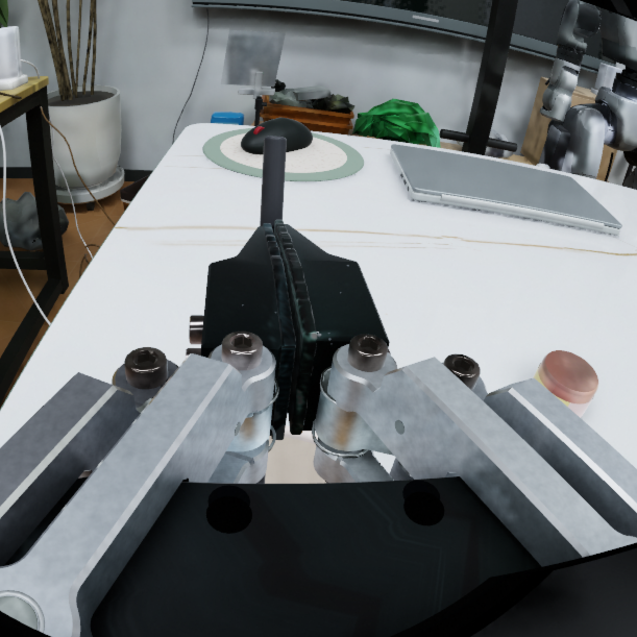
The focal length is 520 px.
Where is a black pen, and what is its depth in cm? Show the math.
Pixel: (275, 163)
Endpoints: (271, 224), (275, 135)
Apparent span = √((275 - 271)² + (224 - 135)²) = 89 px
True span ≈ 2.2 cm
Distance = focal length × true span / apparent span = 520 × 2.2 / 89 = 12.9 cm
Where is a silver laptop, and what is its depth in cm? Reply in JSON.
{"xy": [478, 177], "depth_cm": 60.8}
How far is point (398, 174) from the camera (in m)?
0.64
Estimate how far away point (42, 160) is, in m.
1.40
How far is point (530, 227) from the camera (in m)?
0.54
